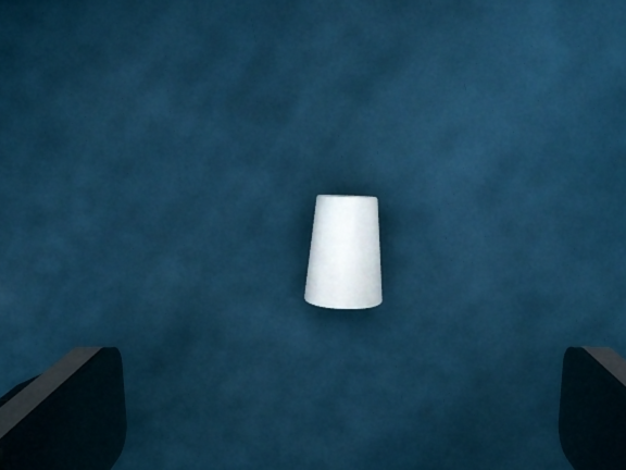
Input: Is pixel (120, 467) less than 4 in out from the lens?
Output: No
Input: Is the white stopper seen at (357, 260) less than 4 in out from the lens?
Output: No
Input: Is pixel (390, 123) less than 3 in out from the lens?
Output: No
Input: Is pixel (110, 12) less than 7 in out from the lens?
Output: Yes
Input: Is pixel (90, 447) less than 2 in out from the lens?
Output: No
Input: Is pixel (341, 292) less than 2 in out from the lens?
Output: No
